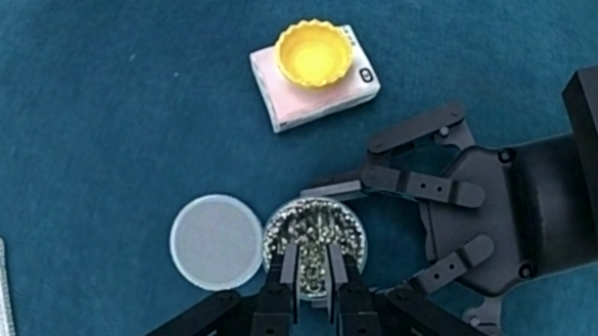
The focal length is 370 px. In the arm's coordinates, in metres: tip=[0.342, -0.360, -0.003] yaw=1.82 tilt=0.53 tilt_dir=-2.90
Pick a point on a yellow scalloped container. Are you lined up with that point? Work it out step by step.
Yellow scalloped container: pixel (303, 48)
Where the gripper would land: (312, 267)
Gap right in the image ≈ -0.005 m
Gap up in the image ≈ 0.139 m
Image right, in the arm's axes = (cos(yaw), sin(yaw)) = (cos(1.82), sin(1.82)) = (-0.247, 0.969)
Image up, in the arm's axes = (-sin(yaw), cos(yaw)) = (-0.969, -0.247)
Move = gap right · image right + gap up · image up = -0.005 · (-0.247, 0.969) + 0.139 · (-0.969, -0.247) = (-0.133, -0.039) m
New position = tip + move = (0.342, -0.360) + (-0.133, -0.039) = (0.209, -0.399) m
Length of the move = √((-0.133)² + (-0.039)²) = 0.139 m
Lined up (within 0.02 m)? 0.139 ≥ 0.02, so no
